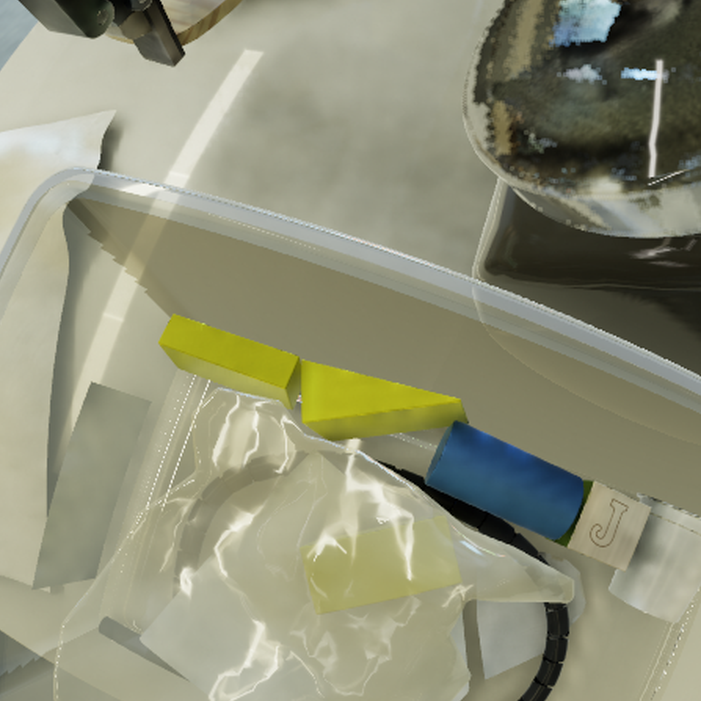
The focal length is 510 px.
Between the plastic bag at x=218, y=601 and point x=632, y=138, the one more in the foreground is point x=632, y=138.
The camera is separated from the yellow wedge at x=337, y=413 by 18.4 centimetres.
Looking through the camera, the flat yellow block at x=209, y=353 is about 19.6 centimetres away.
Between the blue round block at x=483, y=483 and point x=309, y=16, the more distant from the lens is point x=309, y=16.
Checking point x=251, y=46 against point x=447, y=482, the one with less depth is point x=447, y=482.
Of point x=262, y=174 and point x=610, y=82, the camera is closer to point x=610, y=82.
